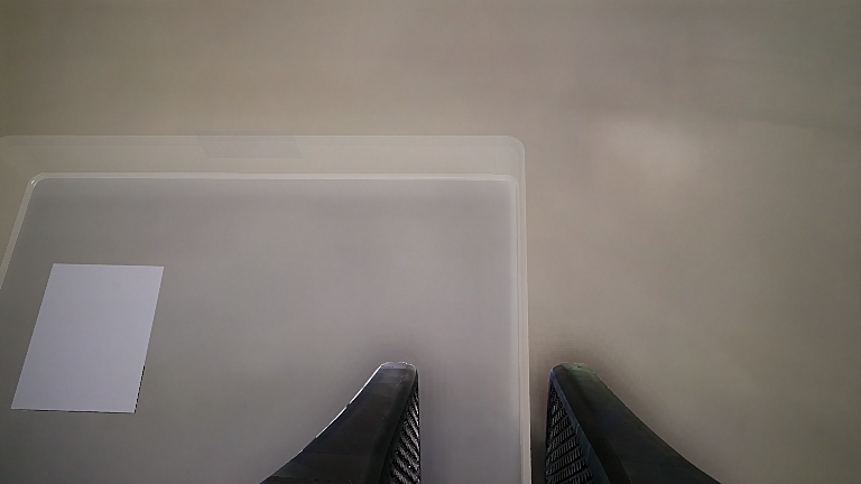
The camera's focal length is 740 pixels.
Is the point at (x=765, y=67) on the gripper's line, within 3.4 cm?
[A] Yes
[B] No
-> B
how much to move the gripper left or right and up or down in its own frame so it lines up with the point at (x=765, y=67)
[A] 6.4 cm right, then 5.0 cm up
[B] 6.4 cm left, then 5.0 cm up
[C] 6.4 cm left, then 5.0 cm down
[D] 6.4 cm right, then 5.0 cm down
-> A
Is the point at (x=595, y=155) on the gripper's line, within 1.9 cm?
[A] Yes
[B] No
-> B
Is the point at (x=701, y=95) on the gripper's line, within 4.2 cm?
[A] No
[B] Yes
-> A
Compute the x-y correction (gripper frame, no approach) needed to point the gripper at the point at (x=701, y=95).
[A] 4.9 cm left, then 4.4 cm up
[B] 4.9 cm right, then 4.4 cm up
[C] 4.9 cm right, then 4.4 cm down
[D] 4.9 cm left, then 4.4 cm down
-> B
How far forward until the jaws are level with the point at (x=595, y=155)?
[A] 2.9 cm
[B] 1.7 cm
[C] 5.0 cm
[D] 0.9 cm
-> C
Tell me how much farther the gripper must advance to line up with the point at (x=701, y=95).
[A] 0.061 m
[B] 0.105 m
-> A
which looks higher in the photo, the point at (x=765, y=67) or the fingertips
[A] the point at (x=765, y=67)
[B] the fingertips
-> A
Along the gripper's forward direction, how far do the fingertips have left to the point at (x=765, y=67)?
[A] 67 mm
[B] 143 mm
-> A
